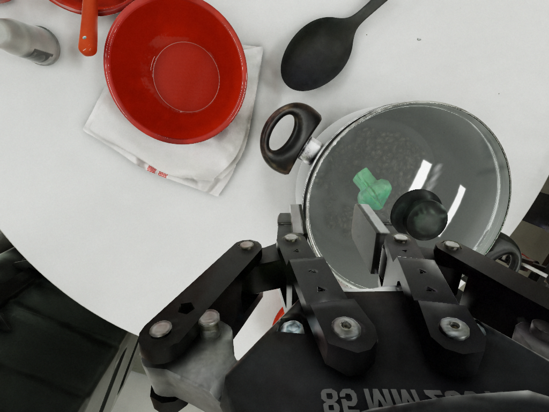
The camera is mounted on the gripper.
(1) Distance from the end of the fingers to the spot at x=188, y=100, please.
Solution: About 31.4 cm
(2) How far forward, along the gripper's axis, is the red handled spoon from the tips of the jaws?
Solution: About 22.3 cm
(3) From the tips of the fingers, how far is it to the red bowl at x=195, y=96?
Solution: About 31.1 cm
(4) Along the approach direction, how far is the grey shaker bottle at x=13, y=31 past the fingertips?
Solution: About 22.1 cm
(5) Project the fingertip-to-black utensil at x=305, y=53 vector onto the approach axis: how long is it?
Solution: About 29.4 cm
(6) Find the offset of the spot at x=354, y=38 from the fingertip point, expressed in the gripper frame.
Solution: Right: 8.1 cm, then up: 12.3 cm, then forward: 30.9 cm
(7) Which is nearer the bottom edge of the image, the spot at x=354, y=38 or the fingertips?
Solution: The fingertips
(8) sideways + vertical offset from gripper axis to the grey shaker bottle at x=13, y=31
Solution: Left: 30.9 cm, then up: 12.0 cm
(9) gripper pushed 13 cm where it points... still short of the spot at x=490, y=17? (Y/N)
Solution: Y
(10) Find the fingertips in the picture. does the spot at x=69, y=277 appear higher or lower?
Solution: Lower
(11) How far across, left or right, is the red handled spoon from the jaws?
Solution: Left: 22.4 cm
